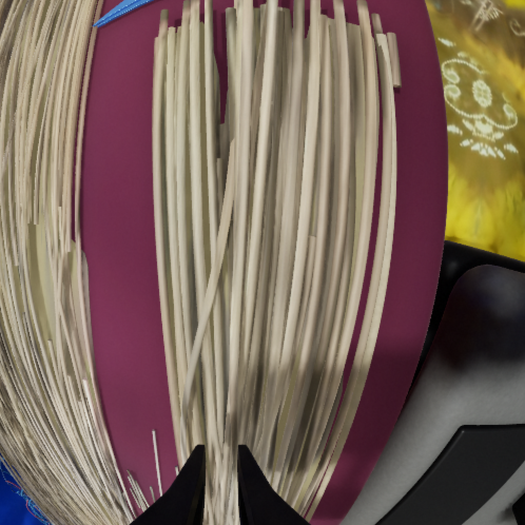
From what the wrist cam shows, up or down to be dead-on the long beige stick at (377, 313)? up
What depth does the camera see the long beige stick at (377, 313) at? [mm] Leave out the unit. 96
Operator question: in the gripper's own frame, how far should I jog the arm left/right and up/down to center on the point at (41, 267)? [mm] left by 111, up by 60
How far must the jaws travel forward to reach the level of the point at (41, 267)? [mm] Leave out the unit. 69
